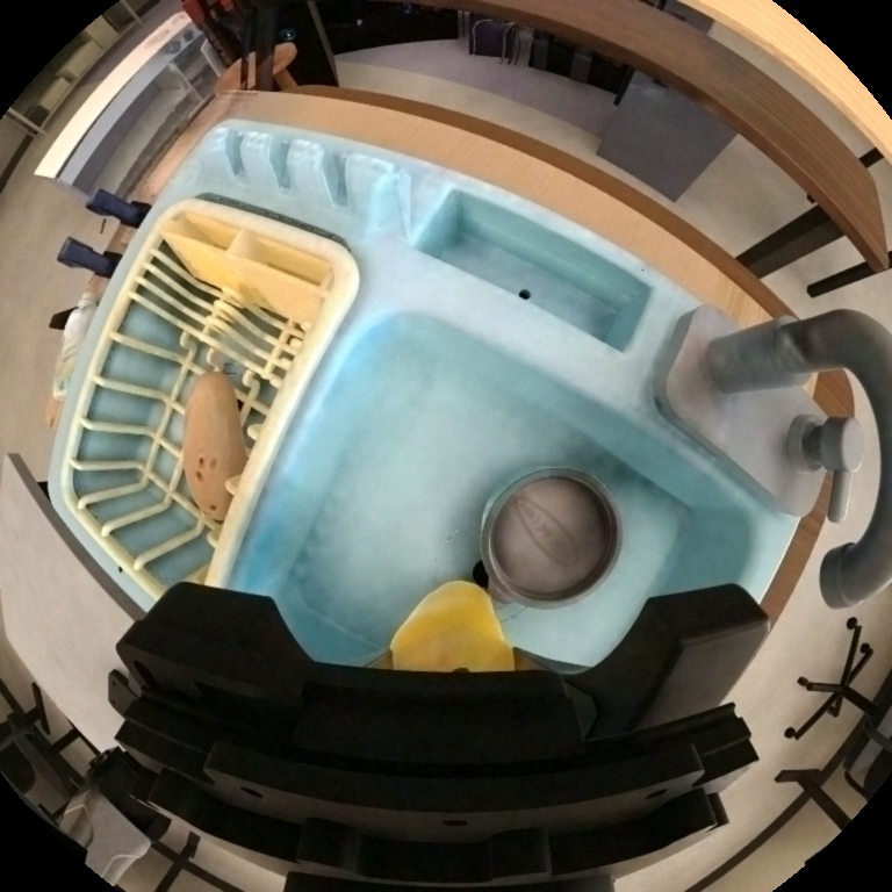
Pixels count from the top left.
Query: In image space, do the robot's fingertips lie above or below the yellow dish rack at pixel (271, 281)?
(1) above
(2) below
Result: 2
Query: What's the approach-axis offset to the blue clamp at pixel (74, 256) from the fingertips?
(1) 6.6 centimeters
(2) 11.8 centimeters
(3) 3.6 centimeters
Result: 2
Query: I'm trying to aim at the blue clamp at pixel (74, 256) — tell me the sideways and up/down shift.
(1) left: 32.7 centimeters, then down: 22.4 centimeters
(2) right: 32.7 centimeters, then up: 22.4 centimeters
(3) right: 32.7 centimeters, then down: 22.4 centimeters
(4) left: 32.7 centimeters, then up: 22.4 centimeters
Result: 4
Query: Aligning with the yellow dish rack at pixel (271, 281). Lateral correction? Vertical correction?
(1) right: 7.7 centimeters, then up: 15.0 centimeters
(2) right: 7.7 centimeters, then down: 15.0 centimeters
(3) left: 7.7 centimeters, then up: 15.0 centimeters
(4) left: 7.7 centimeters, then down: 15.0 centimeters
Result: 3
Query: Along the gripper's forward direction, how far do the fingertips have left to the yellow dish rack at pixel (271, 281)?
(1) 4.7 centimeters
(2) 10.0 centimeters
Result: 1
